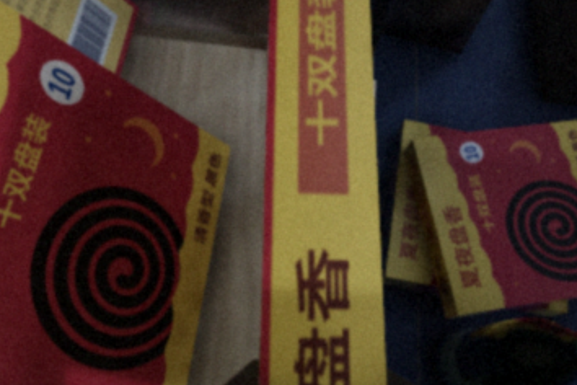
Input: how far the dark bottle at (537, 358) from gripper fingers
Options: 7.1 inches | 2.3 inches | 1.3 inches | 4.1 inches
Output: 7.1 inches
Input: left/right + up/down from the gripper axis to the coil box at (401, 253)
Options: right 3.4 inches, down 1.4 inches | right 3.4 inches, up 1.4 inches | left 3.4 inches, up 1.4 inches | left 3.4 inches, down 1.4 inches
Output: right 3.4 inches, down 1.4 inches
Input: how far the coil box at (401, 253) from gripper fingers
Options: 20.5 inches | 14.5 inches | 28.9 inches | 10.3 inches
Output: 10.3 inches
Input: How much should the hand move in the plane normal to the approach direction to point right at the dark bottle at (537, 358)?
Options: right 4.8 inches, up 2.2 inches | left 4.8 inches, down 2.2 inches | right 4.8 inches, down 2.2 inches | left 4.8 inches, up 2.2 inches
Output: right 4.8 inches, down 2.2 inches
